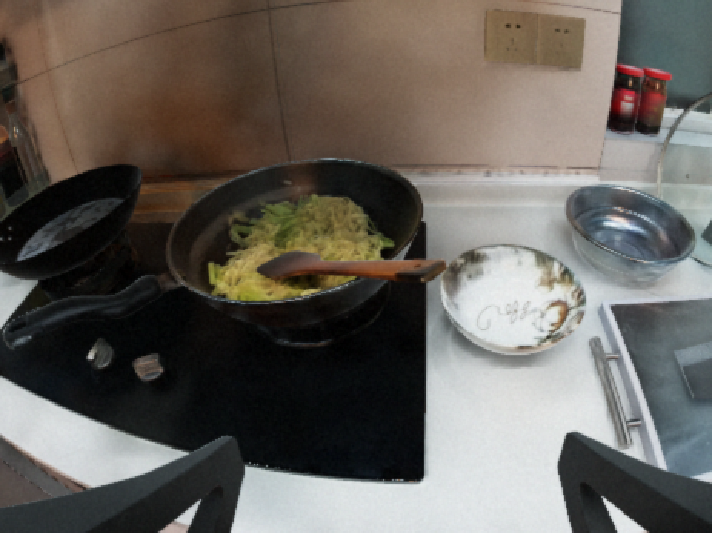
<question>how far is the black frying pan @ (185,244) off the gripper centerline, left or right? [cm]</question>
<answer>26.9 left</answer>
<question>How far does the TCP still need to travel forward to reach the level of the black frying pan @ (185,244)? [cm] Digits only.</question>
<answer>34.4</answer>
<question>What depth would a depth sensor at the camera report for the white patterned bowl @ (500,317)? [cm] Digits only.</question>
<answer>47.3</answer>
<question>Distance from the jaw tips to the grey rectangular slab @ (700,429) along the approach axis? [cm] Digits only.</question>
<answer>17.0</answer>
